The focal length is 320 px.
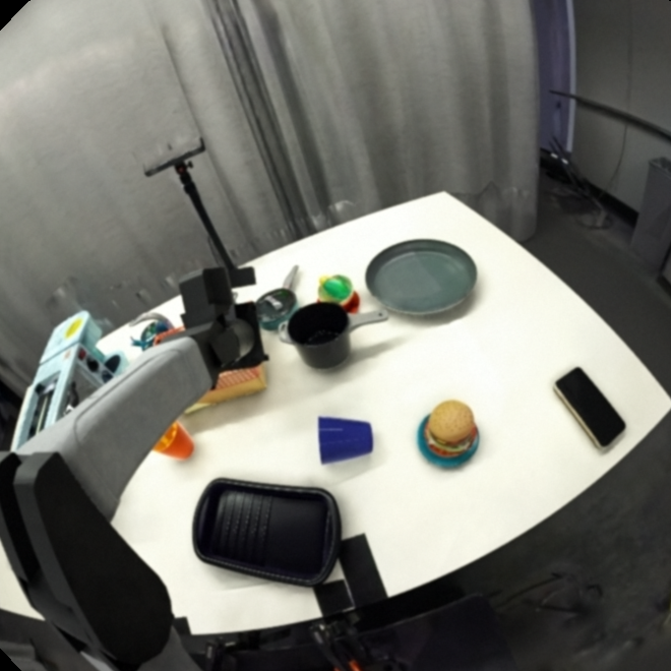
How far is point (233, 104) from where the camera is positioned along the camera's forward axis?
87.0 centimetres

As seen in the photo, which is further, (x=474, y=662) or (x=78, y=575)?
(x=474, y=662)

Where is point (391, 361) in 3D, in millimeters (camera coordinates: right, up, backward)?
(105, -48, -590)

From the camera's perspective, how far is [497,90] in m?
1.05

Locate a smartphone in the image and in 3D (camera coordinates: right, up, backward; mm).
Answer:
(586,410), at (409, -122, -403)

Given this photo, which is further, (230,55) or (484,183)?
(484,183)

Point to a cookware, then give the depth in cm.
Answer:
(286, 297), 74.4 cm

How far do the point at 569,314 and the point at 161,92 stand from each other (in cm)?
144.6

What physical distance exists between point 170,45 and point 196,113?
0.31m

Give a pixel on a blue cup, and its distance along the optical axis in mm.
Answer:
[358,440], 449 mm

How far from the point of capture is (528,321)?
0.56 metres

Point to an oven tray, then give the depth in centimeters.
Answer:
(238, 532), 44.0 centimeters

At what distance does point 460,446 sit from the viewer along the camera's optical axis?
0.42m

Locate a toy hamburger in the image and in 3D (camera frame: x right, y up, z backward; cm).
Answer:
(451, 424), at (15.9, -12.2, -41.0)

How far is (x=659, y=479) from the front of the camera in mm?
729

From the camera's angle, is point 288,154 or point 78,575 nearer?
point 78,575

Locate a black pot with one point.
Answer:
(331, 331)

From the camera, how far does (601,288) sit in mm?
1407

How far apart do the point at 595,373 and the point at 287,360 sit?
61.0cm

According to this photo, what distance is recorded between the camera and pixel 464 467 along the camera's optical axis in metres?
0.43

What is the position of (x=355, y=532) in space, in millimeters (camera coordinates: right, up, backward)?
(26, -288, -409)

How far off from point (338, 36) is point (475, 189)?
100.0cm

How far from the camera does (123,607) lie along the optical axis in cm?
9.5
